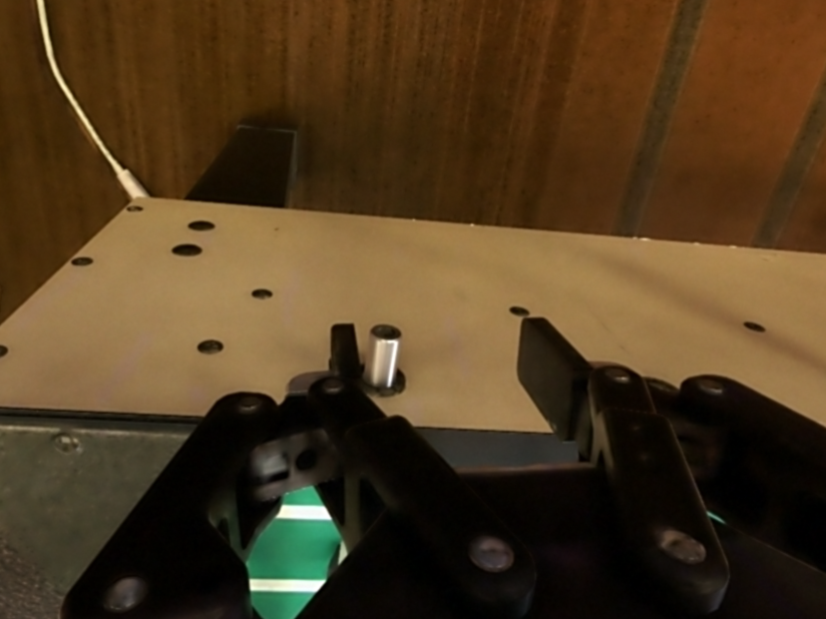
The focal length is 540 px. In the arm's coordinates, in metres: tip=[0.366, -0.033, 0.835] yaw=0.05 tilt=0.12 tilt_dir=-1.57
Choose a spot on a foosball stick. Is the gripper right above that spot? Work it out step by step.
Foosball stick: at (386, 337)
Where the gripper would land: (345, 75)
Gap right in the picture ~ -0.007 m (measured in the arm's xy plane; from this camera angle, the point appears right of the landing spot)
Gap up in the picture ~ -0.041 m
Picture right, in the arm's axes = (cos(yaw), sin(yaw)) = (cos(0.05), sin(0.05)) = (0.999, 0.050)
Picture up, in the arm's axes = (-sin(yaw), cos(yaw)) = (-0.050, 0.999)
Move = gap right * picture right + gap up * picture up = -0.007 * (0.999, 0.050) + (-0.041) * (-0.050, 0.999) = (-0.005, -0.041) m
New position = tip + move = (0.366, -0.033) + (-0.005, -0.041) = (0.361, -0.074) m
Distance to move = sqrt((-0.005)**2 + (-0.041)**2) = 0.041 m
Lined up (within 0.02 m)? 0.041 >= 0.02, so no
